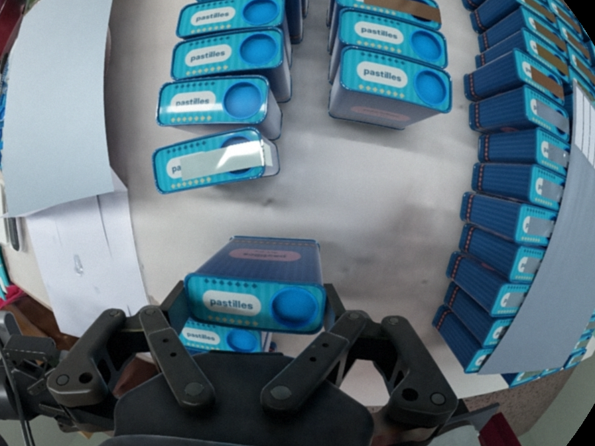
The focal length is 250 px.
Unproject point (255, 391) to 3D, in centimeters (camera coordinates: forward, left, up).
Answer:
(6.6, 1.3, -5.4)

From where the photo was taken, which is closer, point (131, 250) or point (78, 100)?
point (78, 100)

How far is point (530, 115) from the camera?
0.134 metres

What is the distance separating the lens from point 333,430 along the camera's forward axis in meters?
0.053

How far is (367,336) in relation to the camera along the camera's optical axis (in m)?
0.102

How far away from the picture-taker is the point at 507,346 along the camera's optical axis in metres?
0.173

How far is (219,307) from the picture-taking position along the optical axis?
135 millimetres

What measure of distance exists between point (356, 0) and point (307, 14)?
105 mm

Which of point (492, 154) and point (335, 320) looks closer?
point (335, 320)

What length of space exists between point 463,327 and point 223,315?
251mm

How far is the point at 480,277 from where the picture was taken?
0.636 ft

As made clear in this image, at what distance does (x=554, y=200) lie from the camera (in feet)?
0.476

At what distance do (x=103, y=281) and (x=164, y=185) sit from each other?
25.2cm

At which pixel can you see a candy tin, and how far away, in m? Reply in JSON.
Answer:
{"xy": [191, 162], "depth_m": 0.154}

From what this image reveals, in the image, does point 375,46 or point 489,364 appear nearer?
point 375,46

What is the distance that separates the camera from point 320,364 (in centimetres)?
7.2

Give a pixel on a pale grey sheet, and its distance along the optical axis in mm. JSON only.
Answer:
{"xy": [50, 160], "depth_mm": 172}

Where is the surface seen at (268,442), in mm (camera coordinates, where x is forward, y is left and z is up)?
(48, 7, -59)

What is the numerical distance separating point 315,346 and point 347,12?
200 mm
